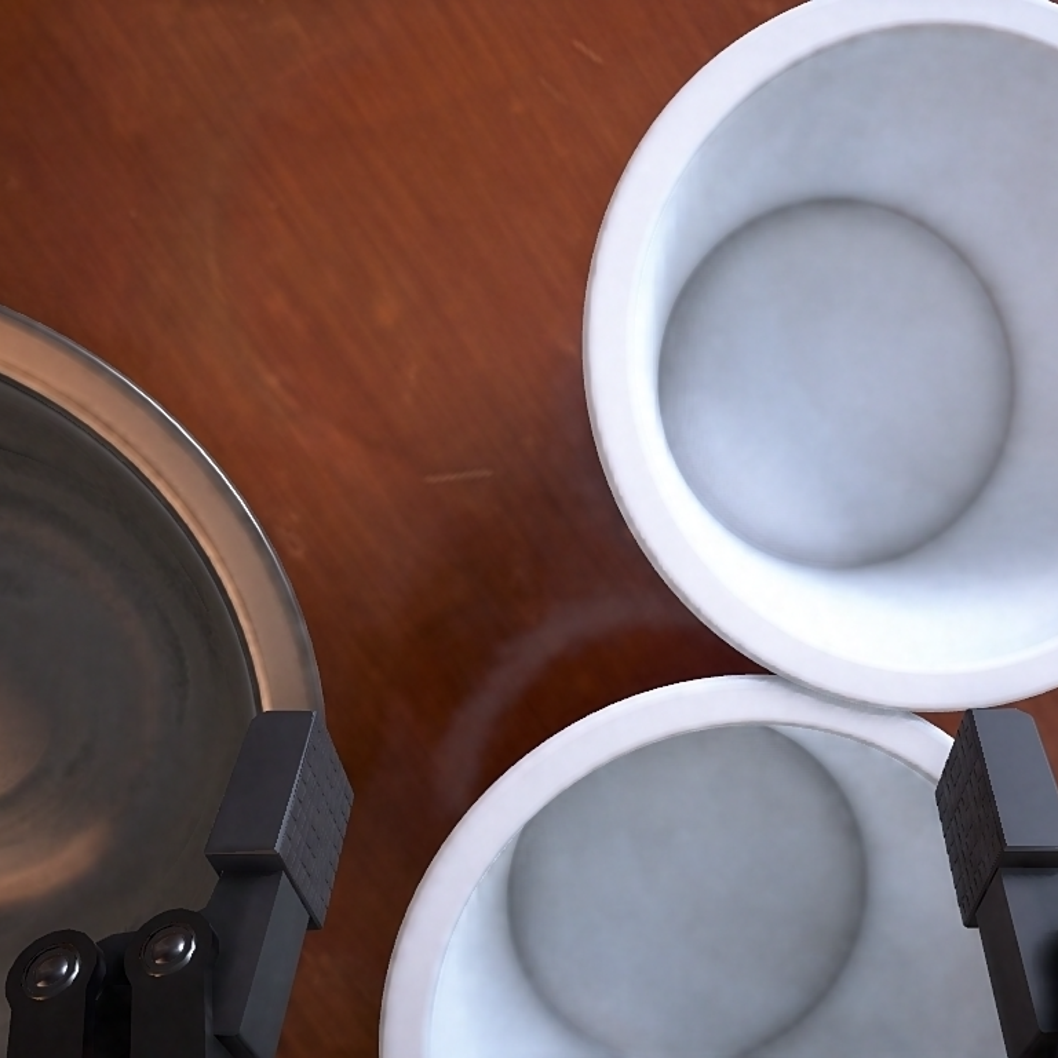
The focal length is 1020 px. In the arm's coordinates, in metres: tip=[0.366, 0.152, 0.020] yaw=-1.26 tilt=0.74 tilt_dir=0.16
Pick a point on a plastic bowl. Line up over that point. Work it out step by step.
Plastic bowl: at (907, 397)
Going straight down, the gripper lands at: (590, 632)
Error right in the picture: about 0.065 m
Error up in the picture: about 0.048 m
Picture right, in the arm's axes = (cos(yaw), sin(yaw)) = (cos(-1.26), sin(-1.26)) = (0.306, -0.952)
Picture up, in the arm's axes = (-sin(yaw), cos(yaw)) = (0.952, 0.306)
Move = error right * picture right + error up * picture up = 0.065 * (0.306, -0.952) + 0.048 * (0.952, 0.306) = (0.066, -0.047) m
Goal = tip + move = (0.366, 0.152) + (0.066, -0.047) = (0.432, 0.105) m
Distance to move = sqrt(0.066^2 + (-0.047)^2) = 0.081 m
Lined up before moving (within 0.02 m)? 0.081 >= 0.02, so no
